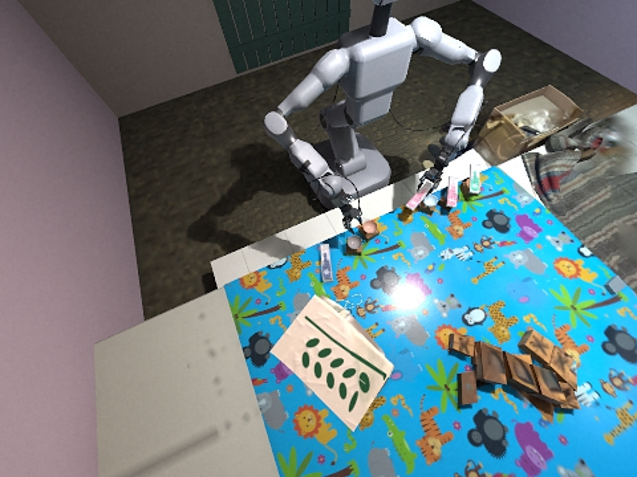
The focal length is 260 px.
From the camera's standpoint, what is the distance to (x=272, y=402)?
1131mm

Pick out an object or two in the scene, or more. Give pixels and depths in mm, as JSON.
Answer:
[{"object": "white bag", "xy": [362, 365], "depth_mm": 1100}, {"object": "brown block", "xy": [515, 378], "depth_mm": 1056}]

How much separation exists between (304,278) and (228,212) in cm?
109.8

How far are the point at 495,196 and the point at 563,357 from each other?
0.856 m

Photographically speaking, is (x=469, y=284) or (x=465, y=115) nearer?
(x=465, y=115)

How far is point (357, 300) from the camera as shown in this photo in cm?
131.6

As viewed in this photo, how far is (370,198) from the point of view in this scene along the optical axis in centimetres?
186.4

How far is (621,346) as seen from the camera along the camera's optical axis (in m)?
1.172

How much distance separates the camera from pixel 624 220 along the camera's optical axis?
143.9 centimetres

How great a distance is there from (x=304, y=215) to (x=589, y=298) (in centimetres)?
168.0

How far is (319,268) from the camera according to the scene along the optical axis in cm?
140.3

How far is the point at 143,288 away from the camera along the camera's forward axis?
186.7cm

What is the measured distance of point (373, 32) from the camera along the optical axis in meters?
1.051

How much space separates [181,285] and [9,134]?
4.003 feet

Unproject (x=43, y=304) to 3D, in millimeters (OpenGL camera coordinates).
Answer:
(-1232, -292, -1113)

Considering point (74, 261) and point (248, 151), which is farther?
point (248, 151)

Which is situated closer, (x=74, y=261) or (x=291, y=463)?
(x=291, y=463)

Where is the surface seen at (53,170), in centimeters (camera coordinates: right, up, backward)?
(-160.9, 41.4, -151.4)
